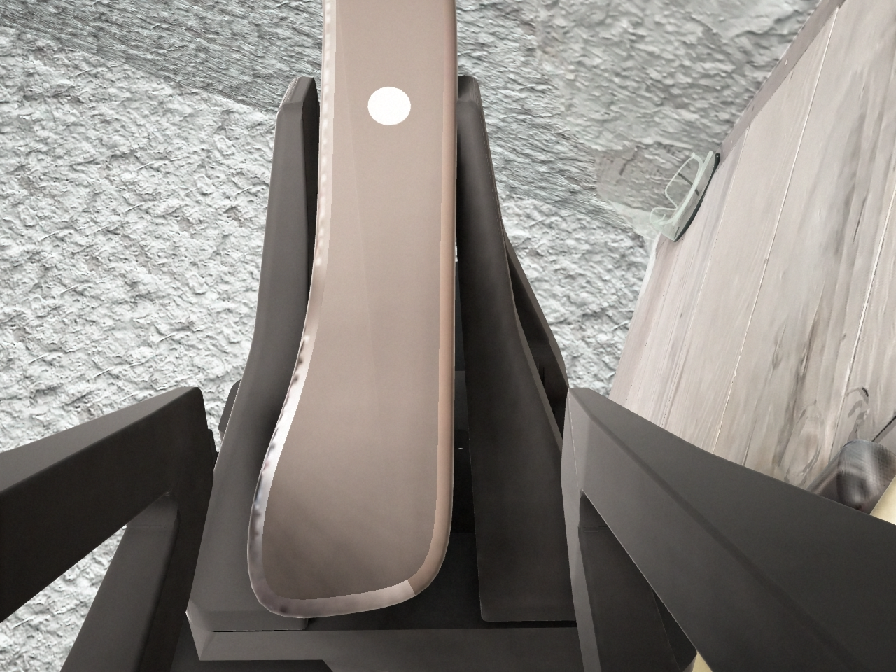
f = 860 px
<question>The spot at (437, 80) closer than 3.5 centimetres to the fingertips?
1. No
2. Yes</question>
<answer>1</answer>
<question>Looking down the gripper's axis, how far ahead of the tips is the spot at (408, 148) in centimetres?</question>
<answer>1.6 centimetres</answer>
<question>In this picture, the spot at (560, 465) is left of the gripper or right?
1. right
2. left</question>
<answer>1</answer>
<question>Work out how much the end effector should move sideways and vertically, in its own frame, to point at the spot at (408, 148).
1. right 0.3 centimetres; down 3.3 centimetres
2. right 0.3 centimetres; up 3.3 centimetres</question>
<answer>2</answer>
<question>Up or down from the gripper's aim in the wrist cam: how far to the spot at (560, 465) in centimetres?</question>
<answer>down 1.3 centimetres</answer>
